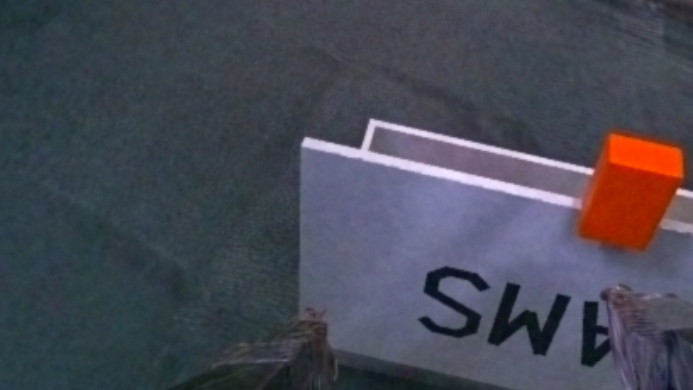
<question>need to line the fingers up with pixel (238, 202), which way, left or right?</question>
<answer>left</answer>
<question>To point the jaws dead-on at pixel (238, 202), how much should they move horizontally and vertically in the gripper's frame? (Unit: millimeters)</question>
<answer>88 to the left, 63 down</answer>
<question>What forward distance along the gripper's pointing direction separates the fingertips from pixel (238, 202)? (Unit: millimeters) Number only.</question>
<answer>169</answer>
